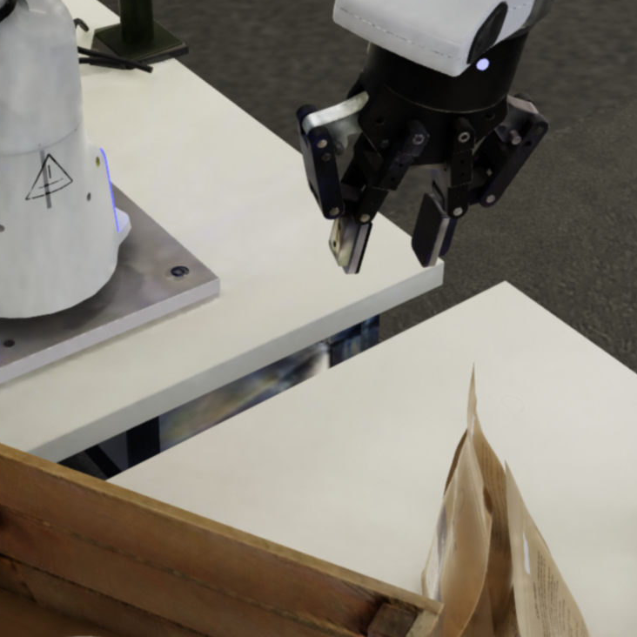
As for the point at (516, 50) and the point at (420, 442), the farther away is the point at (420, 442).
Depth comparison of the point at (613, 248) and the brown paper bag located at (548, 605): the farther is the point at (613, 248).
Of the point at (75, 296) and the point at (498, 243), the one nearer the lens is the point at (75, 296).
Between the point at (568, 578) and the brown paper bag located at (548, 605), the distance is 0.20 m.
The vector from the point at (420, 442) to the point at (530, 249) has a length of 1.46 m.
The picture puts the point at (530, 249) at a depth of 2.60 m.
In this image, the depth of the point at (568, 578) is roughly 1.07 m.
